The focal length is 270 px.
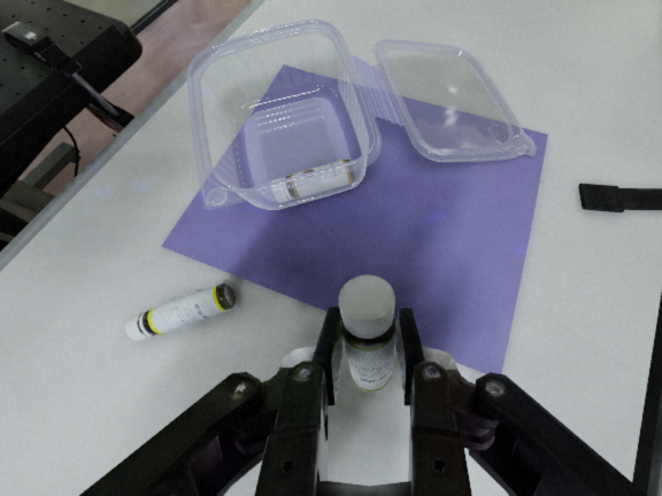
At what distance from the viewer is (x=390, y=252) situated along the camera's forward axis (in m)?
0.25

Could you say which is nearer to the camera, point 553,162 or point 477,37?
point 553,162

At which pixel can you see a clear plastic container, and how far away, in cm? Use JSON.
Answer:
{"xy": [305, 97], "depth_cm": 32.9}

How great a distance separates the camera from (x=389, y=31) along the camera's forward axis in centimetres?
35.0

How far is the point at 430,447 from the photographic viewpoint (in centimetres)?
5.9

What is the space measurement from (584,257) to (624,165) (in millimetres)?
121

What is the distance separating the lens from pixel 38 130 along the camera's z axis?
37.6cm

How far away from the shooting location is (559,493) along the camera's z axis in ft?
0.18

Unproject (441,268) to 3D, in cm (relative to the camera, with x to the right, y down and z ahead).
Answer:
(10.6, 1.8, 23.1)

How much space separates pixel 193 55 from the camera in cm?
154.5

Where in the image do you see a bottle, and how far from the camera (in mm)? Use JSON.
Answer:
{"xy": [375, 351], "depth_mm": 109}

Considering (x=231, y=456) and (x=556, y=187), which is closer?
(x=231, y=456)

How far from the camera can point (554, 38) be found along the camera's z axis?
11.79 inches

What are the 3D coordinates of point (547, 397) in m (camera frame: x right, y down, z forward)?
(0.173, 0.118, 0.184)

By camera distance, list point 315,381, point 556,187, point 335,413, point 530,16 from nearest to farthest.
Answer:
point 315,381, point 335,413, point 556,187, point 530,16

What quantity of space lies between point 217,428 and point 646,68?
52.5cm

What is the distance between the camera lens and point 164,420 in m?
0.24

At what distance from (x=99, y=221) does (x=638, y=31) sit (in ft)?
2.22
